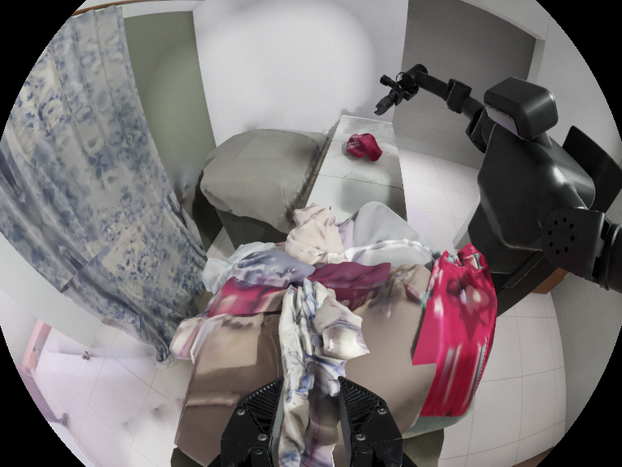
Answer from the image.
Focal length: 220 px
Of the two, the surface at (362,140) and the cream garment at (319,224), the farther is the surface at (362,140).
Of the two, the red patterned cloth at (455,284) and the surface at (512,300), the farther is the surface at (512,300).
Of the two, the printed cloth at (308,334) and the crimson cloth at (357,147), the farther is the crimson cloth.
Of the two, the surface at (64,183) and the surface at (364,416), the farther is the surface at (64,183).
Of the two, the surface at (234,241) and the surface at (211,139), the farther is the surface at (211,139).
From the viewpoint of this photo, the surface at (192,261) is 1568 mm away.
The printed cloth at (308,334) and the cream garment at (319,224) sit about 178 mm from each other.
